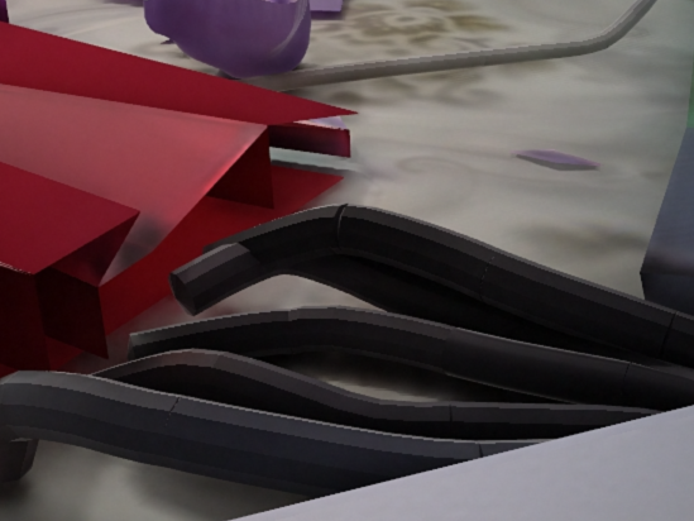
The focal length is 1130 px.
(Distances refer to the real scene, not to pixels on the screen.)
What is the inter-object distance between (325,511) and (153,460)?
0.138ft

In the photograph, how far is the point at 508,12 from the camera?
0.432 meters

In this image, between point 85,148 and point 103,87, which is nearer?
point 85,148

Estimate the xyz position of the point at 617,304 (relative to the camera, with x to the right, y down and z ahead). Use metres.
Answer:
(0.045, 0.007, 0.187)

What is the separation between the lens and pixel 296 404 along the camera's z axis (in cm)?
17.4

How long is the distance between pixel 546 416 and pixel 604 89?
194 millimetres

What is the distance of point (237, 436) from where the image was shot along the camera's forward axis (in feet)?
0.497

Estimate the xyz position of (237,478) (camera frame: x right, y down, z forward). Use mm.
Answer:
(-15, 30, 153)

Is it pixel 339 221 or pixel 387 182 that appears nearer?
pixel 339 221

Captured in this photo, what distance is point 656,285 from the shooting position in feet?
0.627

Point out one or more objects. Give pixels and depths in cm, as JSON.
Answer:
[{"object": "black cords", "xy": [314, 239], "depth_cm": 21.3}, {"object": "crumpled purple paper", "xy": [242, 8], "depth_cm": 33.8}, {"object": "light grey cable", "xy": [407, 66], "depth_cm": 36.0}]

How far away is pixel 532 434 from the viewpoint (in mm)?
169

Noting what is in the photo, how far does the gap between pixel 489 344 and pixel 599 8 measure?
0.896 ft

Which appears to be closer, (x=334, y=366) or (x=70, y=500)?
(x=70, y=500)

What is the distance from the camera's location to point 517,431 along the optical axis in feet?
0.555

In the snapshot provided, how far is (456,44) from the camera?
39.4cm

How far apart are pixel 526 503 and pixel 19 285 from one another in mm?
106

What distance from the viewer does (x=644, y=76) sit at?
13.89 inches
